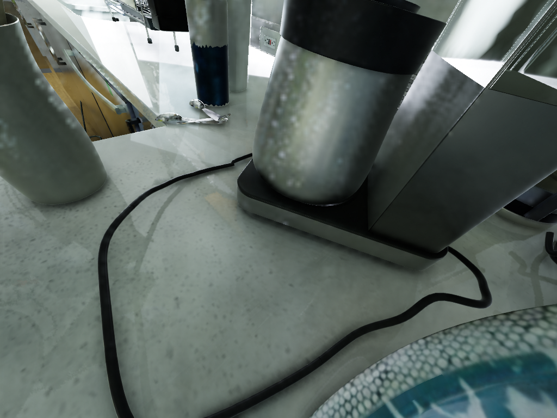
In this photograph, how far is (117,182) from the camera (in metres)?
0.276

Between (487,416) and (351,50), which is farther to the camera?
(351,50)

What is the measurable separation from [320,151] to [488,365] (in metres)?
0.180

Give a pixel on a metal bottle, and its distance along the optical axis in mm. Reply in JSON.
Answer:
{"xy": [204, 31], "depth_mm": 370}

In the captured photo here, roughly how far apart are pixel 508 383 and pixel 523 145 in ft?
0.475

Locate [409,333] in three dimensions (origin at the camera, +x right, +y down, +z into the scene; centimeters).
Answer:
(13.0, 12.4, 20.3)

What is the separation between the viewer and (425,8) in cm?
52.0

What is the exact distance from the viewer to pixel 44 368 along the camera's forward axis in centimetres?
14.8

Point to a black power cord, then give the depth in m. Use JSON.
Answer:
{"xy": [271, 390], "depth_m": 0.154}

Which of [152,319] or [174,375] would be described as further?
[152,319]

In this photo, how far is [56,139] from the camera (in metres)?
0.201

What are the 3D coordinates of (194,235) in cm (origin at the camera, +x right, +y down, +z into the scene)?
(-9.9, 3.1, 24.0)

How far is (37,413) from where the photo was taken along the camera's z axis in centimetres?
13.4

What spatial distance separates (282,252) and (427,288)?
0.579 ft

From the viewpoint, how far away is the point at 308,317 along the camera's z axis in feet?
0.652

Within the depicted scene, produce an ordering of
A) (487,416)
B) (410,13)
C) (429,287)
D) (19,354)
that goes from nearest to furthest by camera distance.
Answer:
(487,416)
(410,13)
(19,354)
(429,287)

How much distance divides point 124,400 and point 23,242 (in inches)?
7.84

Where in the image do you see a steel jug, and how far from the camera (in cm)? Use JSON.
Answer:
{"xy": [312, 87], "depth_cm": 16.5}

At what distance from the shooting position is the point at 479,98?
12.8 centimetres

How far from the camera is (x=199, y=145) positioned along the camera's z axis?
1.187 ft
